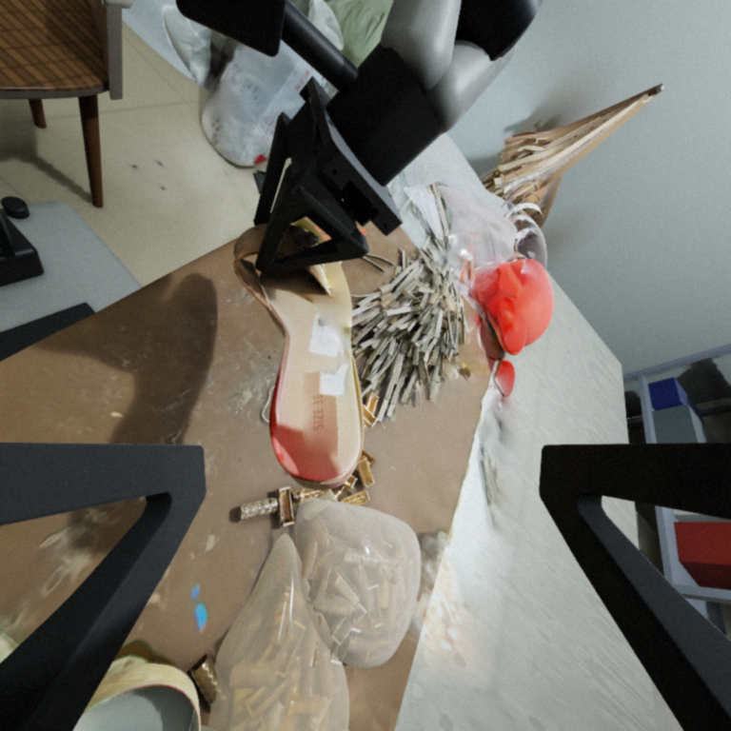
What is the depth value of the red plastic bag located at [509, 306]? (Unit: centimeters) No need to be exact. 66
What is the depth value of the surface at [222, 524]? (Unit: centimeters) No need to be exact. 29
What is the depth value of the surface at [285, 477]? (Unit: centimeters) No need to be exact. 34
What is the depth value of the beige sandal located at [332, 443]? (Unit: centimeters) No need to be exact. 19
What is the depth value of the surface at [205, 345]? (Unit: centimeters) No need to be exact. 34
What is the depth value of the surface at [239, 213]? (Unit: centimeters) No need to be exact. 133
